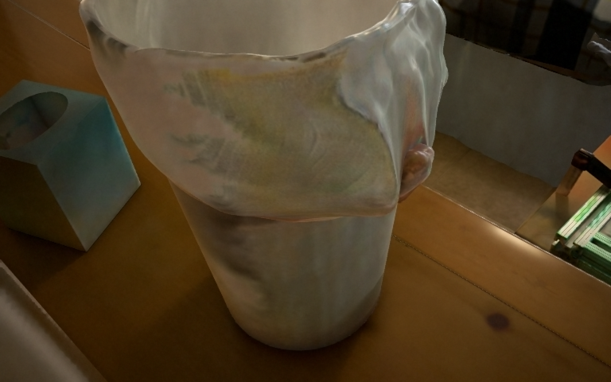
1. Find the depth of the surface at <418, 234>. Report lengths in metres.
0.601
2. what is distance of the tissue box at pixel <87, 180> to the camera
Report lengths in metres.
0.590
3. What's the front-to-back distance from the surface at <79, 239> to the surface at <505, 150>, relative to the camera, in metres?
1.304
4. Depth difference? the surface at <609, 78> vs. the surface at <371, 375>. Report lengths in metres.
1.021
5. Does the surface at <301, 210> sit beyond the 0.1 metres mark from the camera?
Yes.
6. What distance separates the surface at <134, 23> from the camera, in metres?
0.368
